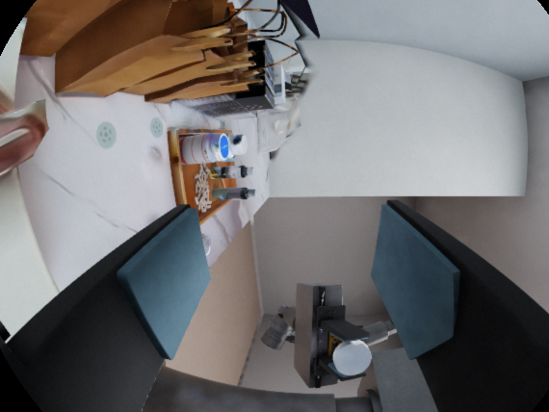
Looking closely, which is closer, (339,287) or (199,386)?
(339,287)

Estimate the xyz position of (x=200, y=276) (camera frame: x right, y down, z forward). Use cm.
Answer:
(-2.5, 2.4, 6.9)

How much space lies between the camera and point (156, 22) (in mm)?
104

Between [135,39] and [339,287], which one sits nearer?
[135,39]

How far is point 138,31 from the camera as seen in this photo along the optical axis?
106 millimetres

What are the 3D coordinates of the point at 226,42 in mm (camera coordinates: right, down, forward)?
(-41, -134, 145)

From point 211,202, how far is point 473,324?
1.710 ft

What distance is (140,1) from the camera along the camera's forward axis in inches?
3.97

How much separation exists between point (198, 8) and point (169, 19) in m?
0.037

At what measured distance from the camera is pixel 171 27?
0.499ft

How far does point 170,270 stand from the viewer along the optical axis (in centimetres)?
5.1

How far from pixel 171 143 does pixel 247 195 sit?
0.719ft

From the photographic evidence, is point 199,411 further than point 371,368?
No

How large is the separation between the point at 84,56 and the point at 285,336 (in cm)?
55.5

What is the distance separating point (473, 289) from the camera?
0.025 m

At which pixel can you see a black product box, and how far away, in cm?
[250,99], 39.7 cm

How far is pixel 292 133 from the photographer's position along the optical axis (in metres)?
1.072

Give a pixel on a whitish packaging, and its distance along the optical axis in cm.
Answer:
(278, 122), 95.8 cm

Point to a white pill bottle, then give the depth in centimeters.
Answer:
(195, 151), 35.9 centimeters

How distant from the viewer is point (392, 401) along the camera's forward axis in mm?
227
